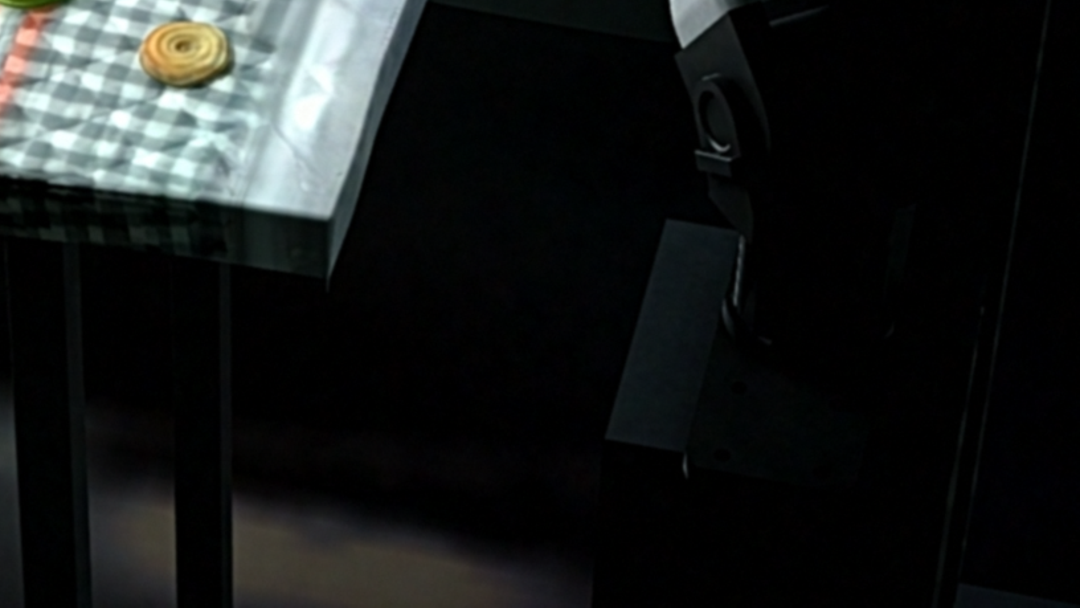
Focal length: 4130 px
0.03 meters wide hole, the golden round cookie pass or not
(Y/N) N.
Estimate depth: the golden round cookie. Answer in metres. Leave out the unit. 1.85
